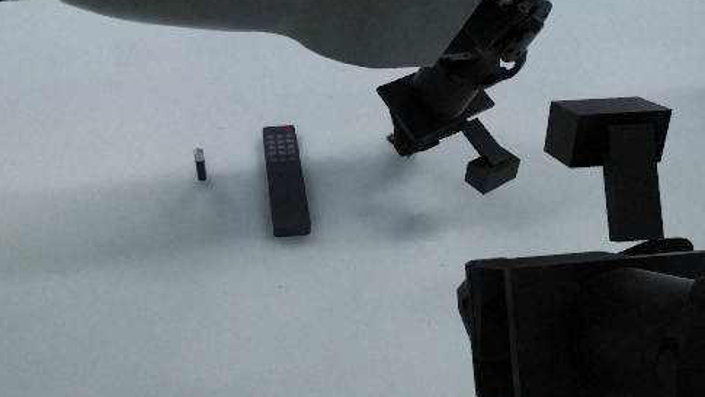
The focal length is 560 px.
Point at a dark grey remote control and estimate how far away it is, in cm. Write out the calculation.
Pixel: (287, 188)
Edge pixels: (267, 181), (303, 177)
Size in the image = √((303 - 267)² + (181 - 177)²) = 36 px
Actual size ≈ 3.8 cm
Distance from the camera = focal length · actual size / size in the image = 560 · 3.8 / 36 = 59.1 cm
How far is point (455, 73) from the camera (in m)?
0.48
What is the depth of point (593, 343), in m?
0.22
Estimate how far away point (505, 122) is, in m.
0.68
